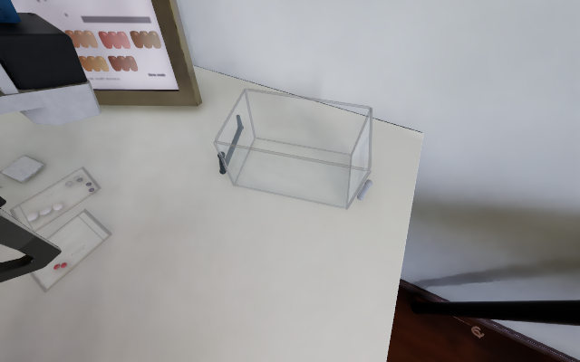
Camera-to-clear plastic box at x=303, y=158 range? Roughly 6.4 inches
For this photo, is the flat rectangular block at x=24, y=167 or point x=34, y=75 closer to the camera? Point x=34, y=75
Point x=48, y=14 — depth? Roughly 9.4 inches
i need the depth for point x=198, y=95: Roughly 11.8 inches
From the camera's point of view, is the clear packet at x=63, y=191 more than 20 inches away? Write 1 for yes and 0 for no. 0
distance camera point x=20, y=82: Roughly 3.8 inches
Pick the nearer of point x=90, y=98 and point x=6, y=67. Point x=6, y=67
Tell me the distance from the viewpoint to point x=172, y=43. Roughly 9.8 inches
